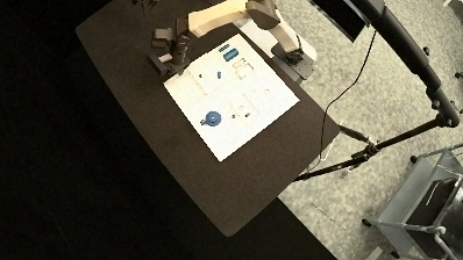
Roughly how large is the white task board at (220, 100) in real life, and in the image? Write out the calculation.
True size ≈ 38.3 cm
Opposite edges: (191, 122), (268, 65)
Apparent size = √((268 − 191)² + (122 − 65)²) = 96 px
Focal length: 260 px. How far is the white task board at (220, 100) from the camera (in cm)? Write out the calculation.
Distance from the camera = focal length × true size ÷ apparent size = 260 × 38.3 ÷ 96 = 103.7 cm
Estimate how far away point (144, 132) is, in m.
0.96
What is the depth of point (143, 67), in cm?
105.7
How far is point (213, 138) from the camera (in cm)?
95.0
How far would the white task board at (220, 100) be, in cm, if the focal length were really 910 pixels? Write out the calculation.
Distance from the camera = focal length × true size ÷ apparent size = 910 × 38.3 ÷ 96 = 363.1 cm
